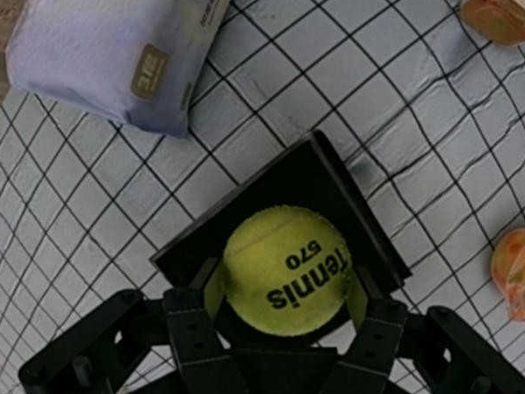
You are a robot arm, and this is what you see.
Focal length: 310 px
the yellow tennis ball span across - 60 mm
